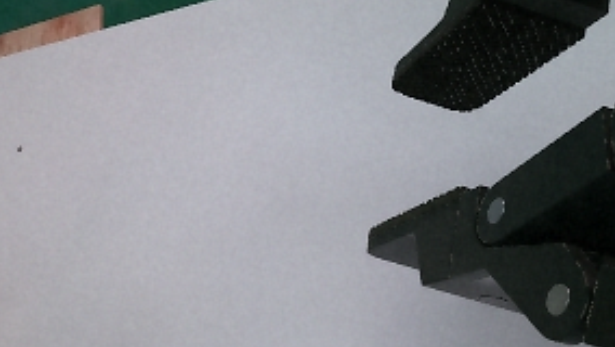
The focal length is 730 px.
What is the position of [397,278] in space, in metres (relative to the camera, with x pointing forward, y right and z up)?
(0.519, 0.059, -0.072)

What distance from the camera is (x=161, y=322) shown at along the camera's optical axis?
550mm

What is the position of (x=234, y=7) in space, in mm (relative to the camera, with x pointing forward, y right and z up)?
(638, -64, 143)

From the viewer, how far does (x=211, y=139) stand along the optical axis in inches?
23.49

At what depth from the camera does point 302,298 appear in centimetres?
53.0

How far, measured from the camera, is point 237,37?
626 millimetres

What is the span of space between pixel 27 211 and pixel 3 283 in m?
0.066

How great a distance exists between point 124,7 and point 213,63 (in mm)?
1057

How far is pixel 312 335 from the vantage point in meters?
0.519

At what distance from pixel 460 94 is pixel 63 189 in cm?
50.8

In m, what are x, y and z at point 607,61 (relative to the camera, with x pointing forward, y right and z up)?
(0.540, 0.197, 0.074)

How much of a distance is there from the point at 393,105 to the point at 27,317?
34.0 centimetres

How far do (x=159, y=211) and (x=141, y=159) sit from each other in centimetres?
5.2

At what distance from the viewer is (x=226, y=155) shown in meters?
0.588

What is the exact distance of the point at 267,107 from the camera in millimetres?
594

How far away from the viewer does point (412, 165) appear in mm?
546

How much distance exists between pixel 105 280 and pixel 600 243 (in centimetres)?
51.3

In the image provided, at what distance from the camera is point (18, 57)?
686 mm
